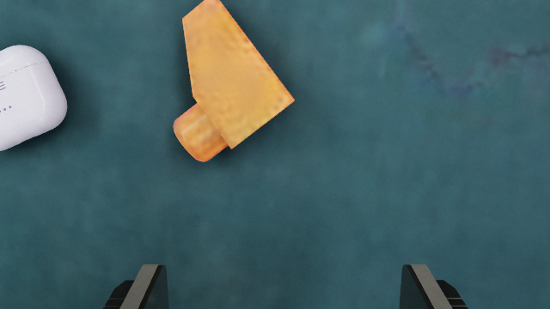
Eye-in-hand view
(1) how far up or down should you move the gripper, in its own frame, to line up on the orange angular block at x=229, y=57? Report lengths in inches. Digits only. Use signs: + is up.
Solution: 2.7
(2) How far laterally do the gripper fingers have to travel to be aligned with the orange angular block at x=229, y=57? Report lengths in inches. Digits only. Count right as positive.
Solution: -0.9
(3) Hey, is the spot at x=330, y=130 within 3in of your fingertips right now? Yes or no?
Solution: no
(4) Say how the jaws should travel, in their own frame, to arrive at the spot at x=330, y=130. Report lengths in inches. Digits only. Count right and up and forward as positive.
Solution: 1.0, 1.1, 4.3
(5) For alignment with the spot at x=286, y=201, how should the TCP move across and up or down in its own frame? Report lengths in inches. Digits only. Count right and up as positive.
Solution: 0.1, -0.4
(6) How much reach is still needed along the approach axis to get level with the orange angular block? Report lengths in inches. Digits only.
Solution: 3.4
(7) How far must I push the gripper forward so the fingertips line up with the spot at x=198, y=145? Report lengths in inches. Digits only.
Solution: 3.3
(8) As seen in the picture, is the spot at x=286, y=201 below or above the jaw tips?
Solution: above
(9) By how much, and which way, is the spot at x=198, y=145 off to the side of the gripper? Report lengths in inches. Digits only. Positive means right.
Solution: -1.6
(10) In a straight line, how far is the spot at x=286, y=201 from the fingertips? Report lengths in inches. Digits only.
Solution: 4.1
